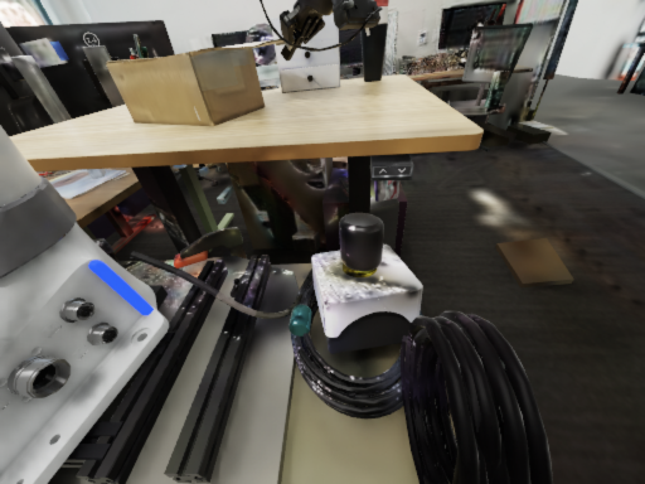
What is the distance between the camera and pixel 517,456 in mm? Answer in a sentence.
The distance from the camera to pixel 517,456 comes out to 93 millimeters.
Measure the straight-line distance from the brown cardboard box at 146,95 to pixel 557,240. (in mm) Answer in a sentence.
Going straight from the brown cardboard box at 146,95 to pixel 557,240 covers 2039 millimeters.
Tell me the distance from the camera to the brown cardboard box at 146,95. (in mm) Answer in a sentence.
In this image, the depth of the brown cardboard box at 146,95 is roughly 484 millimeters.
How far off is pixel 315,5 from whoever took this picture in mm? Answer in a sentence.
The depth of pixel 315,5 is 469 millimeters.
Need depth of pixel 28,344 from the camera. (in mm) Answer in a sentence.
The depth of pixel 28,344 is 167 millimeters.
